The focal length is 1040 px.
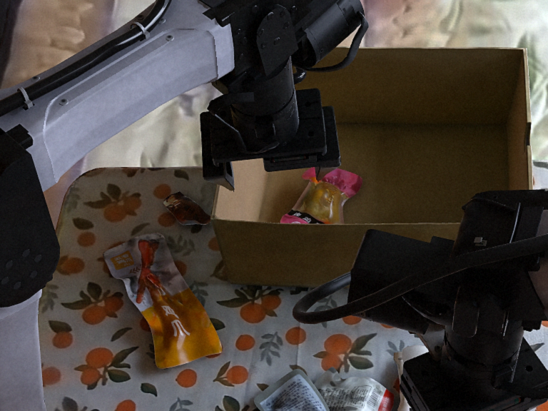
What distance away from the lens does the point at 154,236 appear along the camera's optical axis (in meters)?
1.168

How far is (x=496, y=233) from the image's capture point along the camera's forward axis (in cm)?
67.5

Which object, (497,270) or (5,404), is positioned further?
(5,404)

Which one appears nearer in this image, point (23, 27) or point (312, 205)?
point (312, 205)

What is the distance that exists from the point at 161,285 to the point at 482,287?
53.0 centimetres

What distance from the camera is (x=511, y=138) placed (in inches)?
45.89

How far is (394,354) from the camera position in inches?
41.43

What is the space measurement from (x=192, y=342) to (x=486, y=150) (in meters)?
0.408

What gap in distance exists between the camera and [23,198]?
67.0 centimetres

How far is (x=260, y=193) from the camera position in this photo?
118.5 cm

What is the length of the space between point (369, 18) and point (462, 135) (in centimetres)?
59.3

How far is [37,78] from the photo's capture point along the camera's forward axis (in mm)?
704

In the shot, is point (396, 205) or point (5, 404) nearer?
point (5, 404)

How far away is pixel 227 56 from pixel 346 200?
17.79 inches

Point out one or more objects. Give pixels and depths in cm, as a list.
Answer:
- brown candy (182,213): 119.1 cm
- snack pack (188,342): 108.3 cm

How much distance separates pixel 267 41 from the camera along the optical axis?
77.2 centimetres

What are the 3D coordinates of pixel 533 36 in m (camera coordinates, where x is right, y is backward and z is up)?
(0.421, -1.688, 0.274)

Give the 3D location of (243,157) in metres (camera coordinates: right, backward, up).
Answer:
(-0.026, -0.907, 0.042)
